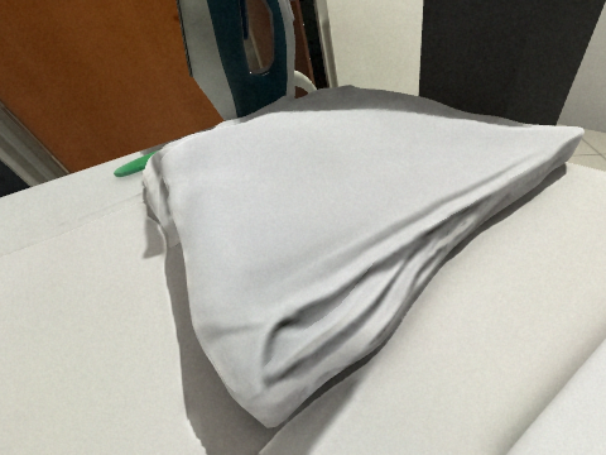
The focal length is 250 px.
Find the distance between the point at 500,192 and the camera. Report lengths in centimetres. A rough figure will do.
Roughly 11 cm from the viewpoint.
What's the range from the camera to the point at 260,49 in centimetres? A rough figure will do.
About 131 cm from the camera.
How much larger is the depth of the point at 278,266 than that of the point at 326,368 in centimetres? A rough figure will do.
Depth difference is 2 cm.
